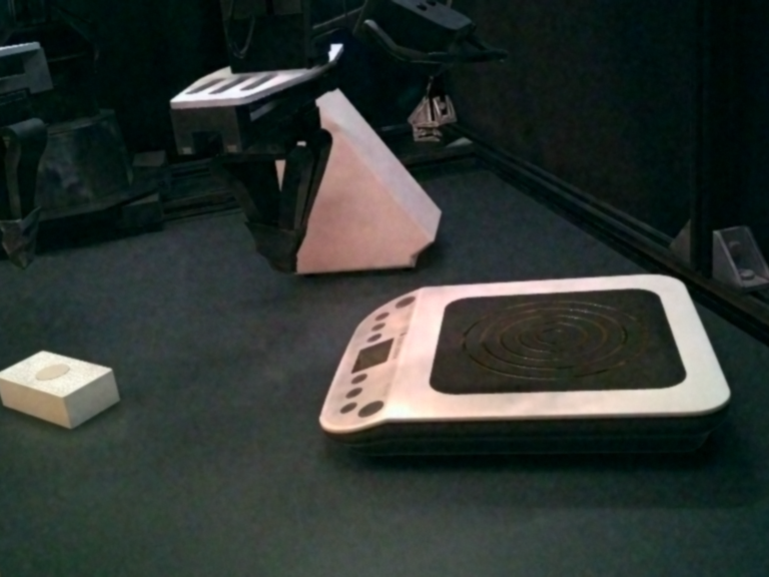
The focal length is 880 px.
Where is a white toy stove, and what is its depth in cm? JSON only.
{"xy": [396, 400], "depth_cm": 40.0}
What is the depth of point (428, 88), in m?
1.05
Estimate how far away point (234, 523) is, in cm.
38.7
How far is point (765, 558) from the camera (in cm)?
31.9
